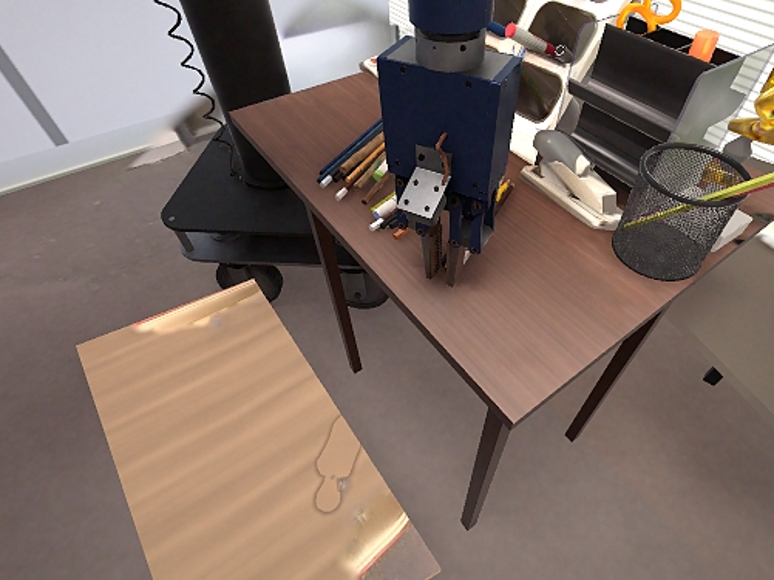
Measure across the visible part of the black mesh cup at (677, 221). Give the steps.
Real size ≈ 12.5 cm
Opposite edges: (657, 279), (705, 147)
Size in the image = sqrt((705 - 657)^2 + (279 - 147)^2) = 140 px
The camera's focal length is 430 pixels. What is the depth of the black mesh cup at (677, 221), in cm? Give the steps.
Distance from the camera = focal length * real size / size in the image = 430 * 12.5 / 140 = 38.4 cm
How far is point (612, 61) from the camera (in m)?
0.445
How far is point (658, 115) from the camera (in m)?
0.429
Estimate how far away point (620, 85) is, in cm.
45.0
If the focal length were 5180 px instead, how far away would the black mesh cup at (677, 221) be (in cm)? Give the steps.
Distance from the camera = focal length * real size / size in the image = 5180 * 12.5 / 140 = 462.5 cm
